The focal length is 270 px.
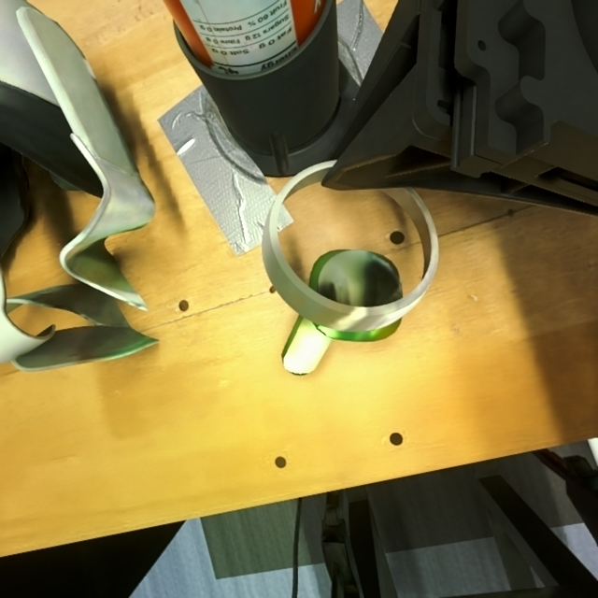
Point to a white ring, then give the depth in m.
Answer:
(370,313), 0.115 m

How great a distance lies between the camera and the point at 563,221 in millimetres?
165

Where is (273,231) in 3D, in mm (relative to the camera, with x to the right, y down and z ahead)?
(-12, -31, 124)

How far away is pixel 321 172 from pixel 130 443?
0.235m

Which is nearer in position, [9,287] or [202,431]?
[202,431]

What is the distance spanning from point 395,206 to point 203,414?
7.85 inches

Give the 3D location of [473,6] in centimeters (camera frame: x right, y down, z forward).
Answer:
(3.9, -6.5, 6.1)

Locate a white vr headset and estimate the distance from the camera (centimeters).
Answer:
[46, 121], 14.6 centimeters

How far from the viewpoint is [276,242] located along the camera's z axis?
12.2 centimetres

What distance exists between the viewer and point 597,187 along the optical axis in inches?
3.51

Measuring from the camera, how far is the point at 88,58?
0.722ft

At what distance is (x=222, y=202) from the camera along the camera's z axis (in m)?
0.200

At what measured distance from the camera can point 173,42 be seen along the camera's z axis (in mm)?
208

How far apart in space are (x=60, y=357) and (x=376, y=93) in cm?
20.9

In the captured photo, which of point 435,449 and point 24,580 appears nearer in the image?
point 435,449

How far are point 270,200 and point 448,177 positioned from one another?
0.114 metres

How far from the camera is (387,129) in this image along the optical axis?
87 millimetres

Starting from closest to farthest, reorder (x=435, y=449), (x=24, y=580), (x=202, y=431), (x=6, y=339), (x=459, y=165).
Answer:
(x=459, y=165), (x=6, y=339), (x=435, y=449), (x=202, y=431), (x=24, y=580)

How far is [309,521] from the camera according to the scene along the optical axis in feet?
3.413
